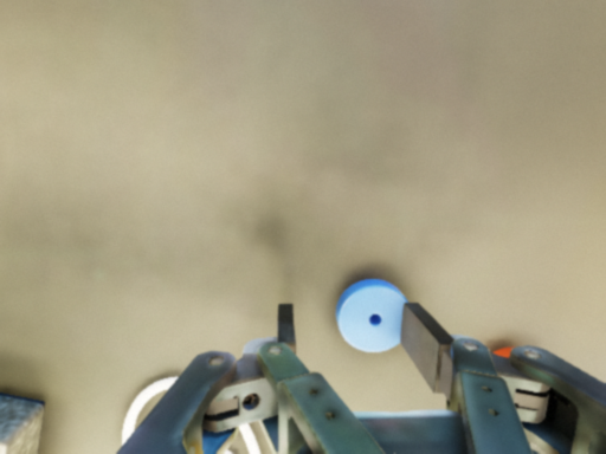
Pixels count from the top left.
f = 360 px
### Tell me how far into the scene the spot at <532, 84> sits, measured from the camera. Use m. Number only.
0.159

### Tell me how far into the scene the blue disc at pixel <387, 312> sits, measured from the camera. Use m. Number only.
0.169

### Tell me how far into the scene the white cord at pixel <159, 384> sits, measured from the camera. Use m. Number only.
0.179

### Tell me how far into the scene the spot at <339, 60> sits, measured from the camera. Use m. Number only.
0.155

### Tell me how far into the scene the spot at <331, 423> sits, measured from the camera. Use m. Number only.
0.079

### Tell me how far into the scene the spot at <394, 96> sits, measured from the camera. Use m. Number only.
0.159

